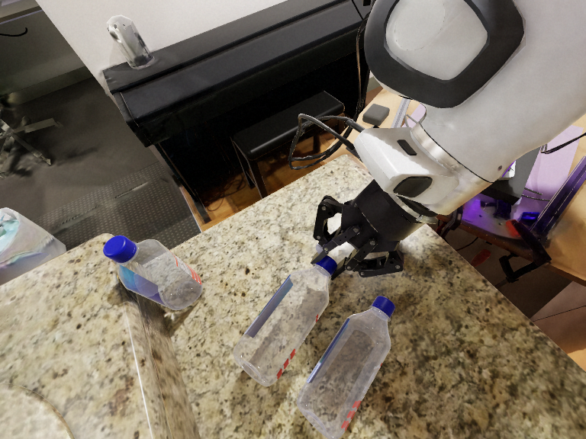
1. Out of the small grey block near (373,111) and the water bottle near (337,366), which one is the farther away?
the small grey block
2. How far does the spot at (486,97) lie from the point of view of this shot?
0.184 meters
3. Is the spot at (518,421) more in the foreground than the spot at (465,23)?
nope
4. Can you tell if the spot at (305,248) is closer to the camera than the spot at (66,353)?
nope
